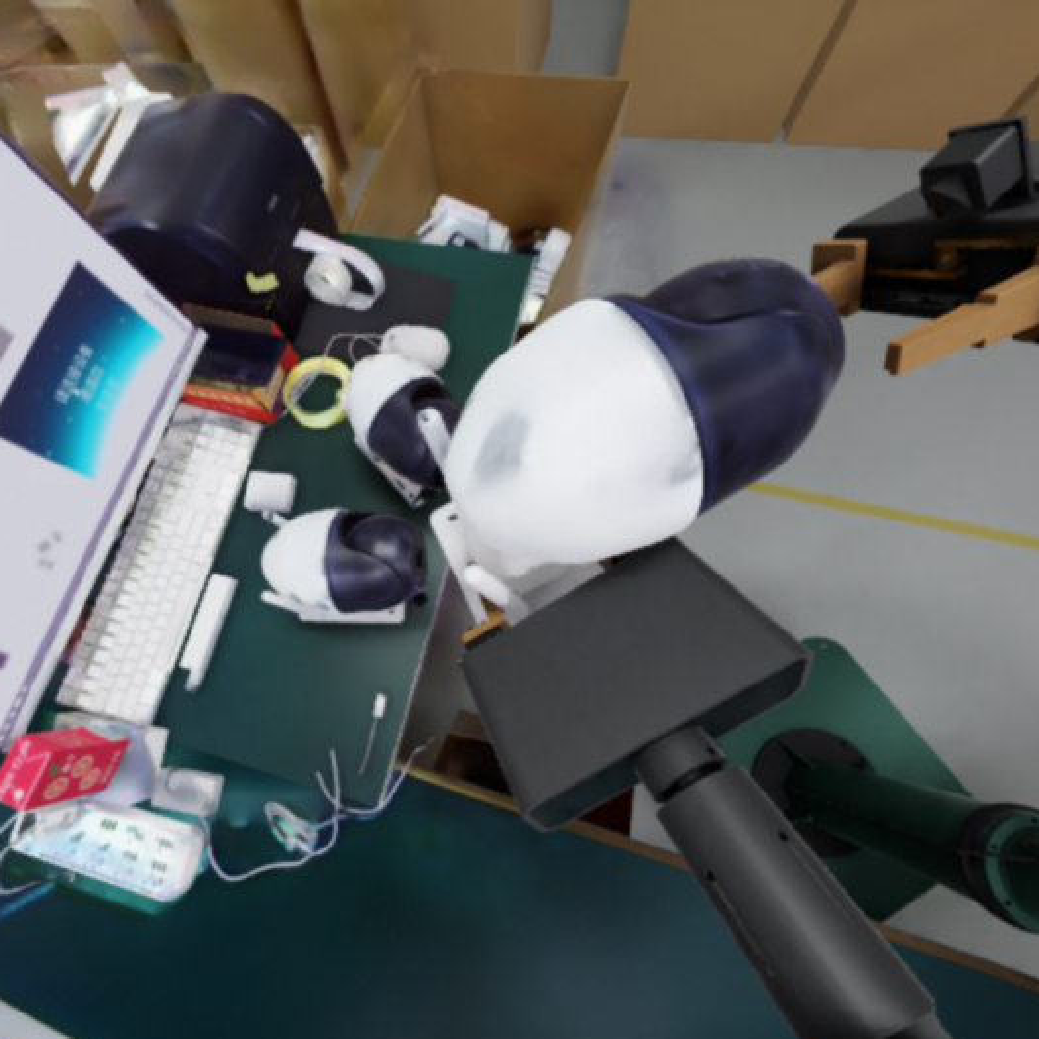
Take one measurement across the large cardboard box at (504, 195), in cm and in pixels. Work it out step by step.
True span: about 47.8 cm
Endpoints: (375, 165), (600, 218)
Apparent span = sqrt((600 - 375)^2 + (218 - 165)^2) = 231 px
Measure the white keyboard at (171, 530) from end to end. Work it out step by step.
True span: about 45.4 cm
Endpoints: (102, 716), (216, 410)
Apparent span = sqrt((216 - 102)^2 + (716 - 410)^2) = 327 px
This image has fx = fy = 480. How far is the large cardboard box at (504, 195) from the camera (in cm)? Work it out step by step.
Depth = focal length * true span / apparent span = 480 * 47.8 / 231 = 99.3 cm
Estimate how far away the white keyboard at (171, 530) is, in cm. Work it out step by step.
Depth = focal length * true span / apparent span = 480 * 45.4 / 327 = 66.6 cm
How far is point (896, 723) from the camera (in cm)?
102.8
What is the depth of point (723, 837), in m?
0.178
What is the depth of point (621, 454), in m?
0.181
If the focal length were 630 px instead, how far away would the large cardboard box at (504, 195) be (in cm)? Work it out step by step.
Depth = focal length * true span / apparent span = 630 * 47.8 / 231 = 130.4 cm
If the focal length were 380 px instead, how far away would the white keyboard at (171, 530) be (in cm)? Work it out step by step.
Depth = focal length * true span / apparent span = 380 * 45.4 / 327 = 52.8 cm
